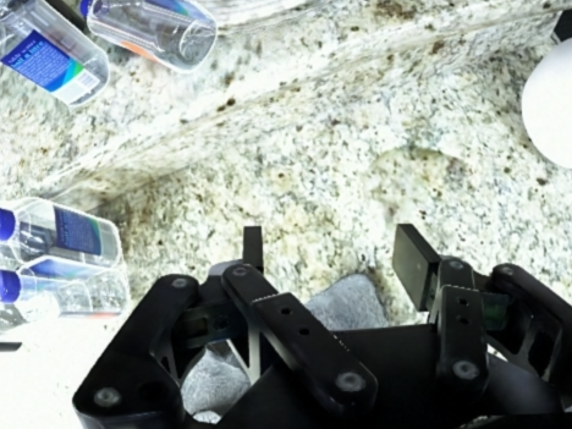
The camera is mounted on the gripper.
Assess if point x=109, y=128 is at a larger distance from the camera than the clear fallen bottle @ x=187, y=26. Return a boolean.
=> True
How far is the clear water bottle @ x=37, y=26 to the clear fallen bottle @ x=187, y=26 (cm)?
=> 13.2 centimetres.
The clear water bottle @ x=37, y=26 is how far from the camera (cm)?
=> 25.9 centimetres.
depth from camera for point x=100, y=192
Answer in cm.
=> 45.0 centimetres.
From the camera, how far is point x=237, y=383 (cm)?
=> 36.1 centimetres.
